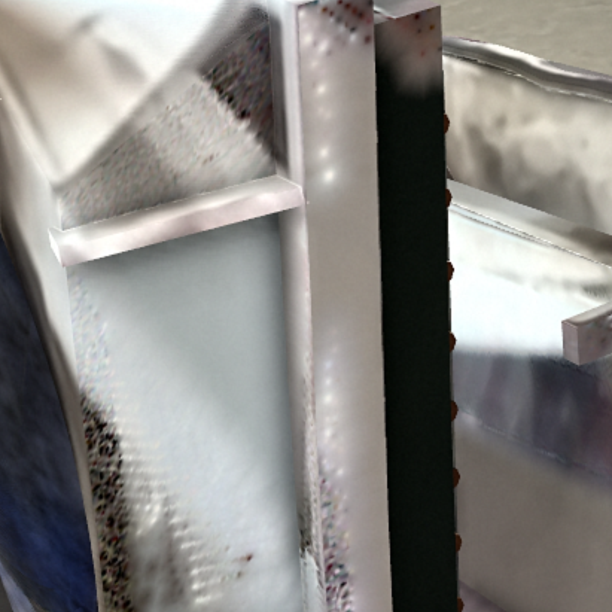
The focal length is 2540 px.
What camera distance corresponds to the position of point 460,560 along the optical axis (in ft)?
3.047

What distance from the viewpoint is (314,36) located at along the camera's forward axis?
0.609 metres

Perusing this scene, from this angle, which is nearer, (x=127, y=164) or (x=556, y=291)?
(x=127, y=164)

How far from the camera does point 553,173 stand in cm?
98.9

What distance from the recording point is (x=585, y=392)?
0.835 m

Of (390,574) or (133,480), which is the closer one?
(133,480)

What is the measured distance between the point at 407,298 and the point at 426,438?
0.043 meters

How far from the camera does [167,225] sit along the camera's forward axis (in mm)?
611

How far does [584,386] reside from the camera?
0.835m

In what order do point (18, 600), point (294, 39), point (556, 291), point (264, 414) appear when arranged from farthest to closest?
point (556, 291), point (18, 600), point (264, 414), point (294, 39)

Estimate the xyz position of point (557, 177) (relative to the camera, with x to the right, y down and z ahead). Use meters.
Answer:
(0.098, -0.050, 0.988)

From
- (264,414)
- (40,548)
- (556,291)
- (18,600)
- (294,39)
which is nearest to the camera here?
(294,39)

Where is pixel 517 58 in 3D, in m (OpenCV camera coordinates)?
(0.083, -0.097, 0.994)

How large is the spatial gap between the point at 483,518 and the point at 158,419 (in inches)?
11.50

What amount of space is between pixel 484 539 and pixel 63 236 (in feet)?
1.131

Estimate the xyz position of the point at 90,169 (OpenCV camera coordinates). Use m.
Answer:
(-0.052, -0.033, 0.608)

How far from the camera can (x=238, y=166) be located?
2.055ft

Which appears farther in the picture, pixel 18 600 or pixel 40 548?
pixel 18 600

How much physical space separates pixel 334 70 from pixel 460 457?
0.320m

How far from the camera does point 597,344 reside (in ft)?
2.513

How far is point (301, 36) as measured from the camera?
60.7cm

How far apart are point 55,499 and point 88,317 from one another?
0.082 m

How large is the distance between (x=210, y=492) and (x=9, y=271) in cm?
7.7
